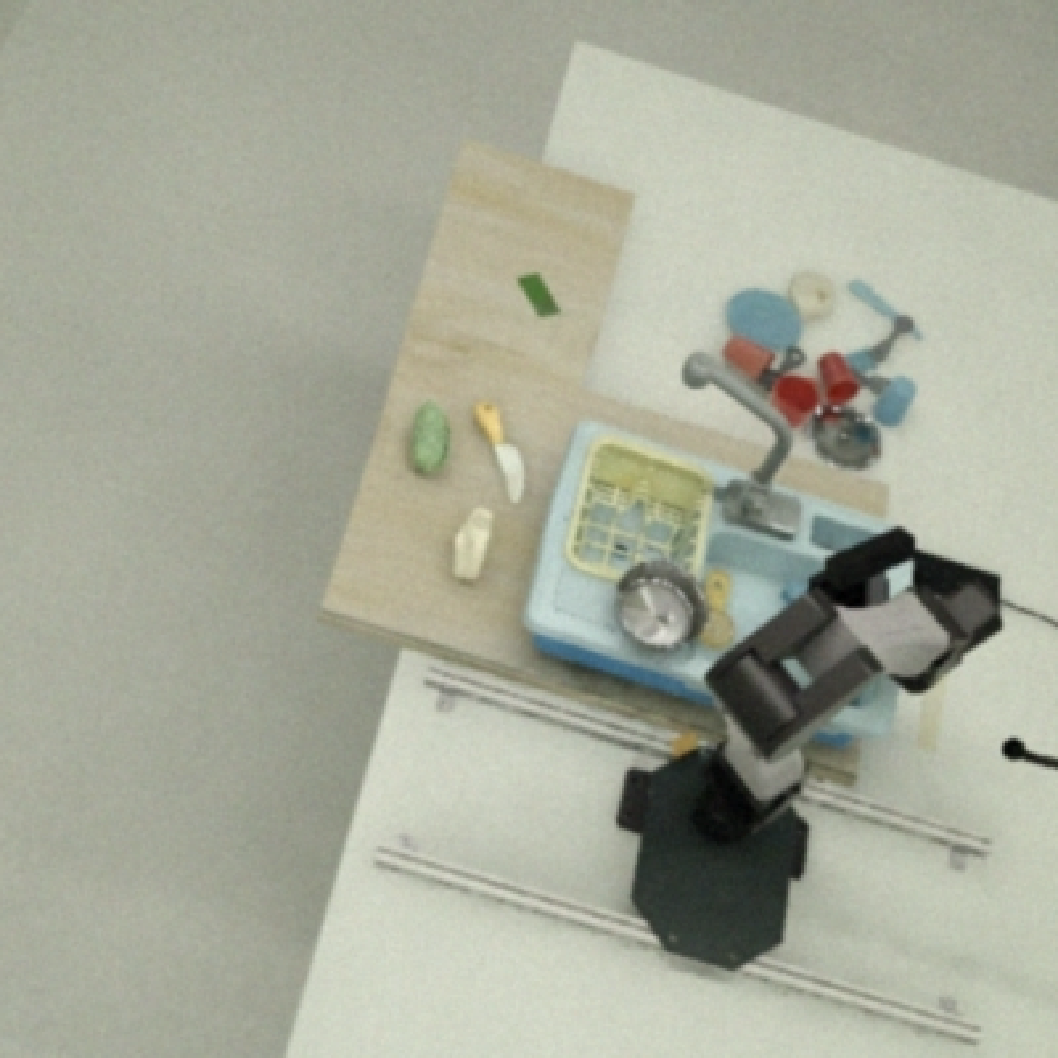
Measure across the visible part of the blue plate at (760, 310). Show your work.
Physical size ≈ 9.9 cm
Edge pixels: (730, 301), (801, 336)
Size in the image = √((801 − 730)² + (336 − 301)²) = 79 px
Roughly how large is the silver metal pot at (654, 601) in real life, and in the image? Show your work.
Physical size ≈ 9.9 cm
Edge pixels: (616, 585), (703, 628)
Size in the image = √((703 − 616)² + (628 − 585)²) = 97 px
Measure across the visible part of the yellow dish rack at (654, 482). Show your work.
Physical size ≈ 14.5 cm
Edge pixels: (574, 499), (705, 530)
Size in the image = √((705 − 574)² + (530 − 499)²) = 135 px
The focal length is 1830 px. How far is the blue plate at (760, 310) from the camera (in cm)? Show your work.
Distance = focal length × physical size / size in the image = 1830 × 9.9 / 79 = 229.3 cm
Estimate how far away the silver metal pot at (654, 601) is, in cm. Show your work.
Distance = focal length × physical size / size in the image = 1830 × 9.9 / 97 = 186.8 cm
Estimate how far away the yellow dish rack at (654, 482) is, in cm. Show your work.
Distance = focal length × physical size / size in the image = 1830 × 14.5 / 135 = 196.6 cm
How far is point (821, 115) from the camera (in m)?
3.685
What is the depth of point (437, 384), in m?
2.085
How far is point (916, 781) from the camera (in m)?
1.957
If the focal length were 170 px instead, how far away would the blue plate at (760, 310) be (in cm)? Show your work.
Distance = focal length × physical size / size in the image = 170 × 9.9 / 79 = 21.3 cm
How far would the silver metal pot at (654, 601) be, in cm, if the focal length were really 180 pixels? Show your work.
Distance = focal length × physical size / size in the image = 180 × 9.9 / 97 = 18.4 cm
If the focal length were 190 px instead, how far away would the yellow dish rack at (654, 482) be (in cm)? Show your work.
Distance = focal length × physical size / size in the image = 190 × 14.5 / 135 = 20.4 cm
